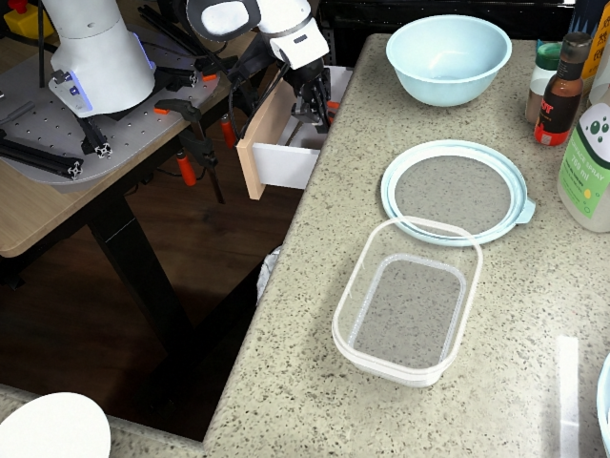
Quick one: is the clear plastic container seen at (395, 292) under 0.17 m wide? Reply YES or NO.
YES.
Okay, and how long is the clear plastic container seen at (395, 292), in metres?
0.19
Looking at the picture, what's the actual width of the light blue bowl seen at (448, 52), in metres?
0.18
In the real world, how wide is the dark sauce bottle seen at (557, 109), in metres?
0.05
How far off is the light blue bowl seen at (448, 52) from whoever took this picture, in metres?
0.90
